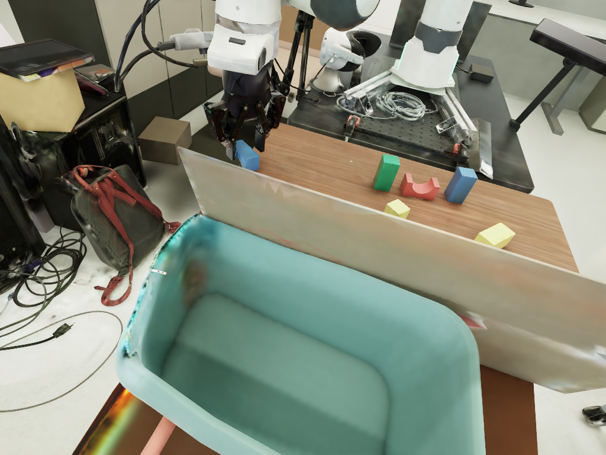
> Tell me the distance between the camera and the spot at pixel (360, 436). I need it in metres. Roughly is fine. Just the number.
0.44
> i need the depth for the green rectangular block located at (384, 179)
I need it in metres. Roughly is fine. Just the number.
0.60
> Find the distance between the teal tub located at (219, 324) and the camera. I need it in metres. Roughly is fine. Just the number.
0.53
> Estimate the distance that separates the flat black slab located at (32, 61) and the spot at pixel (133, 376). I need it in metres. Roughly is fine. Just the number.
1.11
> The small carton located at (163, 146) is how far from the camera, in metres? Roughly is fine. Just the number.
1.72
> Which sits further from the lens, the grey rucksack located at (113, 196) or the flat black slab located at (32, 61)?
grey rucksack
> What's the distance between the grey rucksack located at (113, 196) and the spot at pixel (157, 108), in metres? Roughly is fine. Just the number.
0.89
